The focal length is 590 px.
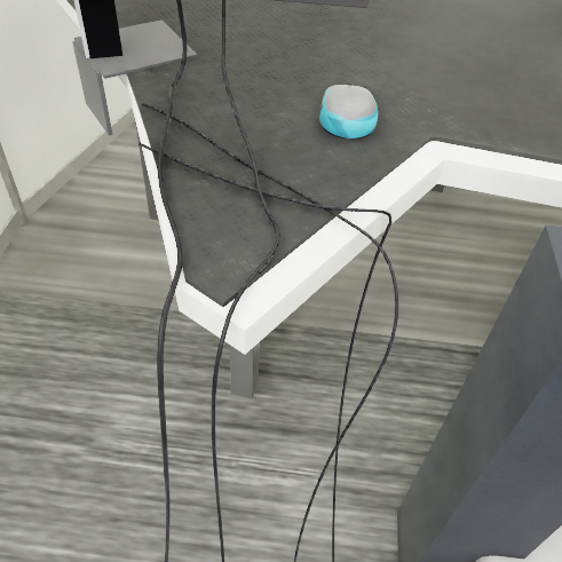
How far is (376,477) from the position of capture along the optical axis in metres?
1.176

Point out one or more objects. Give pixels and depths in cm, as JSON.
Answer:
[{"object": "black cord", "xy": [168, 306], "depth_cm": 47.8}]

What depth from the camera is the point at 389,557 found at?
1.073 metres

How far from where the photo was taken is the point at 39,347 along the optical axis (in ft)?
4.421

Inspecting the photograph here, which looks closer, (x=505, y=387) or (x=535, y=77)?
(x=505, y=387)

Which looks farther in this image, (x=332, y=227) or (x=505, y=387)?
(x=505, y=387)

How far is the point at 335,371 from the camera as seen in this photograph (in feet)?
4.408

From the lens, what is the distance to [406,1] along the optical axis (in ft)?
3.024

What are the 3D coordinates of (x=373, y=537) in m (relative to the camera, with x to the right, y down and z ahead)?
(0.174, 0.481, 1.097)

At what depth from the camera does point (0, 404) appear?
1245mm

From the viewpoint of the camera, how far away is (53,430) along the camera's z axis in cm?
121.0

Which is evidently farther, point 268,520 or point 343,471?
point 343,471

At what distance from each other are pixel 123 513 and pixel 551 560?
0.739 metres

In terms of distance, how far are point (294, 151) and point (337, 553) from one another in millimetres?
781

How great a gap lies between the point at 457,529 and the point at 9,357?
1013mm

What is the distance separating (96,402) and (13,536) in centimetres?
29.5

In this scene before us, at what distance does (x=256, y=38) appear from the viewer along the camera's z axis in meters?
0.811

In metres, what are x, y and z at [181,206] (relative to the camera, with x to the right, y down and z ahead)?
(-0.096, -0.072, 0.567)
